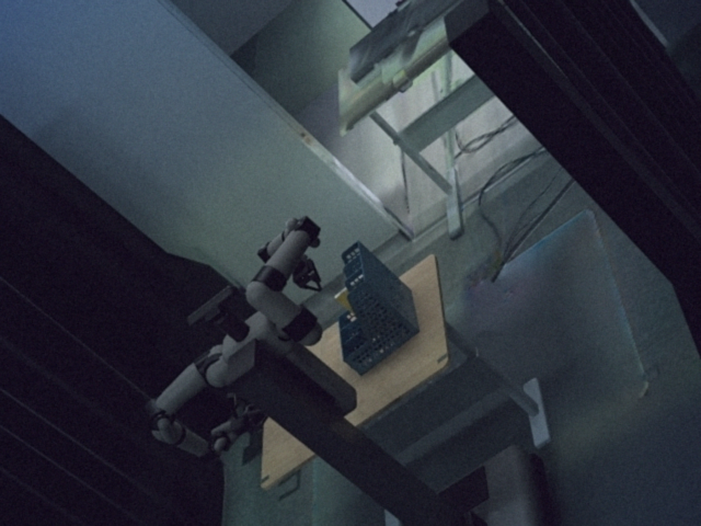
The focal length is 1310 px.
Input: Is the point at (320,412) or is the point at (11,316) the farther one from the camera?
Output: point at (11,316)
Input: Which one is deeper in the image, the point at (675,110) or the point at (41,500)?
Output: point at (41,500)
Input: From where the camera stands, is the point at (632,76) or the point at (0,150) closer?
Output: point at (632,76)
